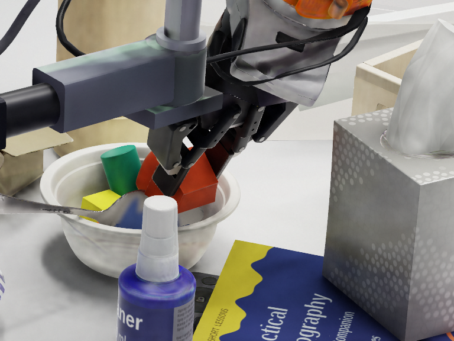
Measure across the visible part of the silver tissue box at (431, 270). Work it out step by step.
Real span ≈ 13.6 cm
Edges: (426, 338), (440, 150)
Span in the image = √((440 − 426)² + (338 − 150)²) = 189 px
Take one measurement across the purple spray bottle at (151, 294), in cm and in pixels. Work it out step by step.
Real span ≈ 5.0 cm
Edges: (118, 293), (194, 296)
Span in the image = √((194 − 118)² + (296 − 293)²) = 76 px
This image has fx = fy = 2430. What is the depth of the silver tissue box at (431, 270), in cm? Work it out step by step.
Distance = focal length × real span / span in the image = 2430 × 13.6 / 189 = 174.9 cm
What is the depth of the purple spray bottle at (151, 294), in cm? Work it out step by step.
Distance = focal length × real span / span in the image = 2430 × 5.0 / 76 = 159.9 cm
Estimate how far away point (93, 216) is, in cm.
184.5
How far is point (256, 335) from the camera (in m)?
1.737
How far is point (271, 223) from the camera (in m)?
1.986
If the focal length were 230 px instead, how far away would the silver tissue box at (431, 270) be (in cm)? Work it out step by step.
Distance = focal length × real span / span in the image = 230 × 13.6 / 189 = 16.6 cm
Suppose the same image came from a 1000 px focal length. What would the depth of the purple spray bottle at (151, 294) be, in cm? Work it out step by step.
Distance = focal length × real span / span in the image = 1000 × 5.0 / 76 = 65.8 cm
